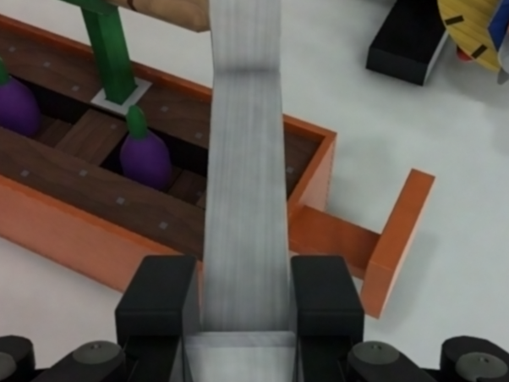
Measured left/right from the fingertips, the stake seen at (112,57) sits 4.5cm left.
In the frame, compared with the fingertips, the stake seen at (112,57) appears higher.
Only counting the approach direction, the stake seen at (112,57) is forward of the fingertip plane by 12.3cm.
